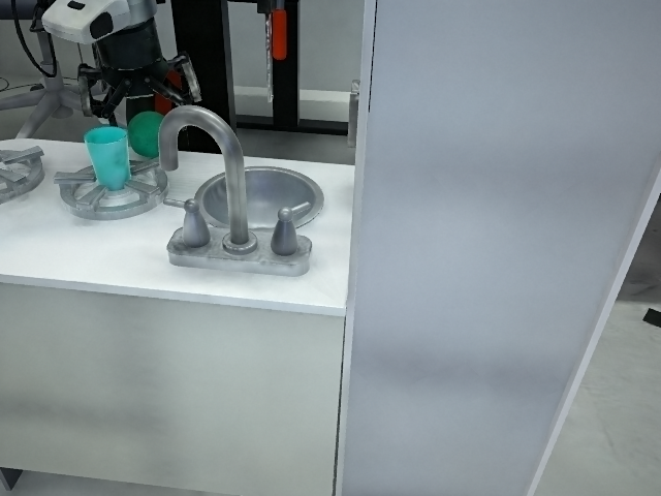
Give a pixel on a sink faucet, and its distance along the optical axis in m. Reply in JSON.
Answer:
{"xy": [167, 153], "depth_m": 0.609}

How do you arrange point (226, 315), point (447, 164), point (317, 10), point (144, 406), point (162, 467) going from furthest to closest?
point (317, 10), point (162, 467), point (144, 406), point (226, 315), point (447, 164)

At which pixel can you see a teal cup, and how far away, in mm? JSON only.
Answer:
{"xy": [114, 165], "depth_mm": 710}

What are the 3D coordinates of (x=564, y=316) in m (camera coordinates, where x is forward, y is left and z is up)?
(0.588, -0.235, -0.069)

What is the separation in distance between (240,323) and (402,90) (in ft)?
1.01

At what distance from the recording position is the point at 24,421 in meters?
0.78

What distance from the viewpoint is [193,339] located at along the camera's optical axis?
25.78 inches

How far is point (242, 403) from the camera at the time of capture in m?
0.71

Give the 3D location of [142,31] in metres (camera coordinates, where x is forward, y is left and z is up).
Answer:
(0.693, 0.223, 0.256)

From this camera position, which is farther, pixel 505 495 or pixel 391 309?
pixel 505 495

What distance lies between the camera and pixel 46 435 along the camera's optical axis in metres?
0.80

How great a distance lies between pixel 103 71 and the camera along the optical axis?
0.74 metres

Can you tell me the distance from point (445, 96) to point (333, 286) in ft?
0.79

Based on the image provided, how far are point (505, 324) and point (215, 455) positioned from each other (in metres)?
0.43

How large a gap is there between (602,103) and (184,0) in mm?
691

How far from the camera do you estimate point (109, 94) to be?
0.77 metres

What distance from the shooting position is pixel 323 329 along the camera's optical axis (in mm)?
625

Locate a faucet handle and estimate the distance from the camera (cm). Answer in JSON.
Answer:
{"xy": [279, 242], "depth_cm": 62.6}

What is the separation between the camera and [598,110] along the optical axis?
1.512 feet

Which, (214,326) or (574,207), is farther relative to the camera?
(214,326)
